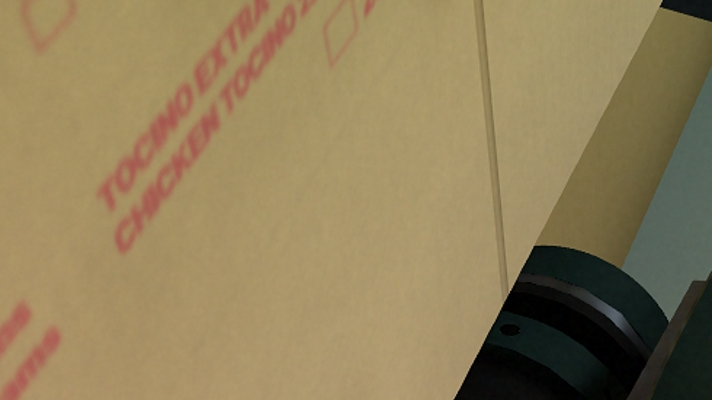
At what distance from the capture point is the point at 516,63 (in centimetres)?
33.4

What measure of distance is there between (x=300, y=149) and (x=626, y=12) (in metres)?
0.216

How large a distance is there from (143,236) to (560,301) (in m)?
0.370

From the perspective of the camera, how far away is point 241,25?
206 mm

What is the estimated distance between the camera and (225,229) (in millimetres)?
216

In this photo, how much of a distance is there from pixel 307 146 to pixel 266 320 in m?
0.033

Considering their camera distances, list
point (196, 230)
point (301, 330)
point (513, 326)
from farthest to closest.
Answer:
point (513, 326), point (301, 330), point (196, 230)

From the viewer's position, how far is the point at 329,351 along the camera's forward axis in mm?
268

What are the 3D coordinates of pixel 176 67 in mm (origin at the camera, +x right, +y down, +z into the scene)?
(-27, -20, 192)

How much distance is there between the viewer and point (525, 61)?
340 millimetres

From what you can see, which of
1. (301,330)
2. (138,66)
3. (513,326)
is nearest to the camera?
(138,66)

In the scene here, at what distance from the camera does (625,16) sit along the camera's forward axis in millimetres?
420

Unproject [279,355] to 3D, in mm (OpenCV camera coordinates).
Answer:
(-15, 30, 247)

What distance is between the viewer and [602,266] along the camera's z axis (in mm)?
568

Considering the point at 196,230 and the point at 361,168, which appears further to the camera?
the point at 361,168

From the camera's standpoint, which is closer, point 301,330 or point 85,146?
point 85,146

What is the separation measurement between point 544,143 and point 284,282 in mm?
151

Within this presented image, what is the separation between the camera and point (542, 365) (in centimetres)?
50.1

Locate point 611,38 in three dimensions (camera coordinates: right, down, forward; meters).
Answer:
(0.080, -0.051, 0.410)

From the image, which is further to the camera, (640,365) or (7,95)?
(640,365)

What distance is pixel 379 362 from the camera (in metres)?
0.296

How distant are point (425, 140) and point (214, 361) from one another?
0.087m

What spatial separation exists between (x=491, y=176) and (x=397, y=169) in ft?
0.212
